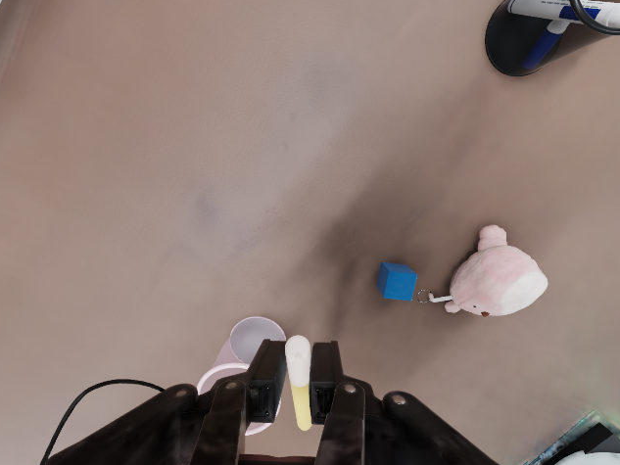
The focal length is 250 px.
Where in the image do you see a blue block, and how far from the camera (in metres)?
(404,279), 0.296 metres

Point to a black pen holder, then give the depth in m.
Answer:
(550,24), 0.210 m

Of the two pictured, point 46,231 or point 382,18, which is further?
point 46,231

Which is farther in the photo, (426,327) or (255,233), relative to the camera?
(426,327)

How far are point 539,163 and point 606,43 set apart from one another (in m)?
0.136

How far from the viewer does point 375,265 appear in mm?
330

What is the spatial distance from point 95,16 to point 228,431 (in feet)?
1.356

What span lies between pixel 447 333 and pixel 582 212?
225 millimetres

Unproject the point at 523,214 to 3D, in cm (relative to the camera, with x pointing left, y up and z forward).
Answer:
(-26.7, 2.2, 31.4)

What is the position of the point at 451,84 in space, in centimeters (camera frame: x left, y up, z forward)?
(-16.0, 16.8, 28.4)

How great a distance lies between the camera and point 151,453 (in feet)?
0.279

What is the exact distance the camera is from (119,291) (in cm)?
34.0

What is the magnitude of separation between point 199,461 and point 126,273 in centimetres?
34.5

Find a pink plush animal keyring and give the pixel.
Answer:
[503,290]

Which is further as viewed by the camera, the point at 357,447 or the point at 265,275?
the point at 265,275

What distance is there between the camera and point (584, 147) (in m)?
0.297

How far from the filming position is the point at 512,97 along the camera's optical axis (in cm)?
28.6

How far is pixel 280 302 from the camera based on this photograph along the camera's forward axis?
34.1cm

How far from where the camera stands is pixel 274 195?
12.25 inches

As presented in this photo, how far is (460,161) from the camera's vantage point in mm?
301
